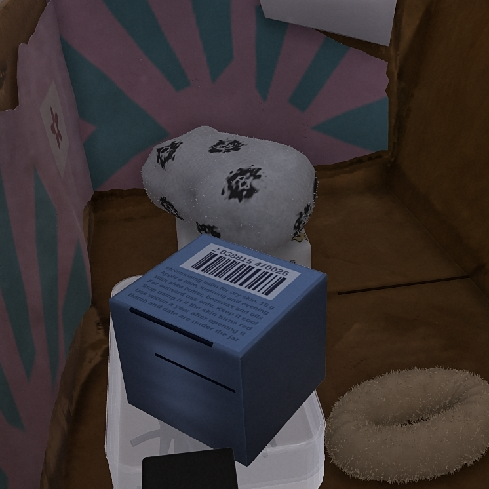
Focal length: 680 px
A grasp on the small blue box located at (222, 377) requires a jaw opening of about 52 mm.
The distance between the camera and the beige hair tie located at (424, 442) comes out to 162 mm.
